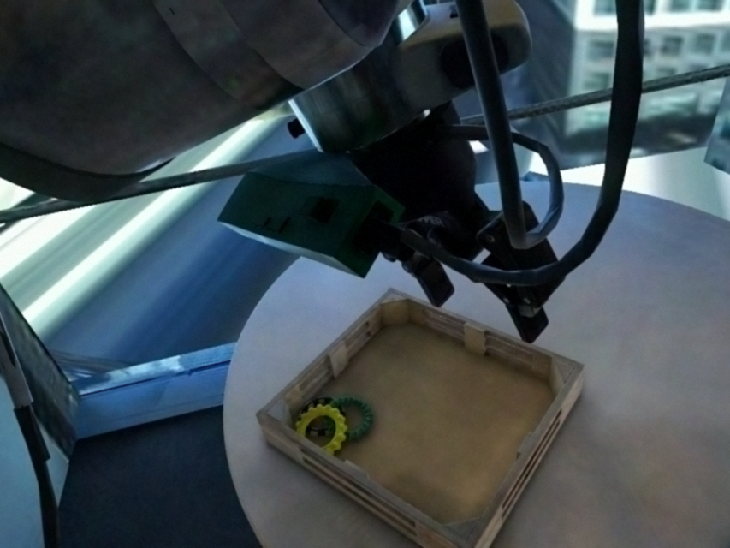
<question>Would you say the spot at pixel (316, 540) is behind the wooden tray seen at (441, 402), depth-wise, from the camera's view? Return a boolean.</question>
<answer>False</answer>
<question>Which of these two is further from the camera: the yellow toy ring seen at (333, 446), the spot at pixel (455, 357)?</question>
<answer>spot at pixel (455, 357)</answer>
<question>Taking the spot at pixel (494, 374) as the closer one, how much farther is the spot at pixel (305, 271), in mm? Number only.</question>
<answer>245</answer>
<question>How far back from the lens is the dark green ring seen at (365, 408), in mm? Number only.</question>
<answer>729</answer>
